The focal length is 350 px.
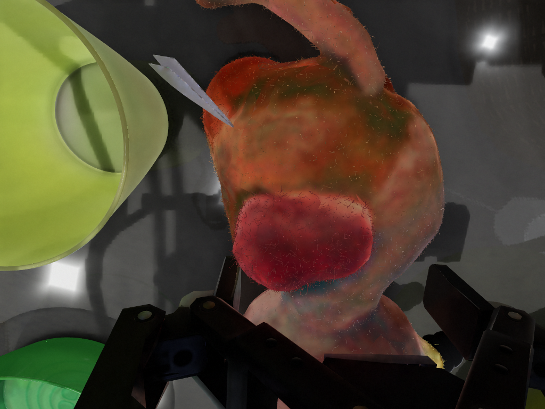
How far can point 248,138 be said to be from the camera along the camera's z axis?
11.6cm

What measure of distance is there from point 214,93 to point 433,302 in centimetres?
12.7

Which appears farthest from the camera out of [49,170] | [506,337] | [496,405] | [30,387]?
[30,387]

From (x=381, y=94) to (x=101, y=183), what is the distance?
12.9 centimetres

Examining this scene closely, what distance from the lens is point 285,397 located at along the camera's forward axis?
77 mm

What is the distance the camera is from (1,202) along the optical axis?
126 mm

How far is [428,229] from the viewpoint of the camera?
12.6cm

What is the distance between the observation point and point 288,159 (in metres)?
0.111

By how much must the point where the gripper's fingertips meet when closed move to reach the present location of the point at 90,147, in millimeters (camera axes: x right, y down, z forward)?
(-118, -58, 2)

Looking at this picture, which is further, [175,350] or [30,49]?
[30,49]

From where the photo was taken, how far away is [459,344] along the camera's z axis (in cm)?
13.3

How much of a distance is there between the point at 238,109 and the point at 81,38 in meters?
0.052

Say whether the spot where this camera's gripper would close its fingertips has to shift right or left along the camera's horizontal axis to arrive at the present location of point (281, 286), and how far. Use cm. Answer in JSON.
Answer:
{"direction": "left", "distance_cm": 2.5}

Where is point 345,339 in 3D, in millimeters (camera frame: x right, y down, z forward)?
(28, 52, 135)

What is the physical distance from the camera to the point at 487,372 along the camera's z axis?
0.082 m

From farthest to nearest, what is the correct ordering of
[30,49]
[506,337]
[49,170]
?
1. [49,170]
2. [30,49]
3. [506,337]

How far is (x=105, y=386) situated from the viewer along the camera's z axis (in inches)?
3.06

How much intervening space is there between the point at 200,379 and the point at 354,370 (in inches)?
1.95

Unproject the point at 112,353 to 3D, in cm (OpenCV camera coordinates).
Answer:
(-4.0, 3.7, 8.7)

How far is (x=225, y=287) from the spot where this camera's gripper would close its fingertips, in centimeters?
6.3

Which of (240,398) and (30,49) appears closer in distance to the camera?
(240,398)

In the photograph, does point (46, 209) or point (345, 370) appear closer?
point (345, 370)

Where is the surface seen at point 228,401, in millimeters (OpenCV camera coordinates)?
(-12, 55, 97)

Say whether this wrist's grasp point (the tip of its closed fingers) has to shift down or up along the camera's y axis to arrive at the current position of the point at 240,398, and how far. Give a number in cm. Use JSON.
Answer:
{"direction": "down", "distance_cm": 2.2}

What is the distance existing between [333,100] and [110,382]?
96 millimetres

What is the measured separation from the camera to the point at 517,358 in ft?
0.287

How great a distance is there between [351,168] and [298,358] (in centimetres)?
5.9
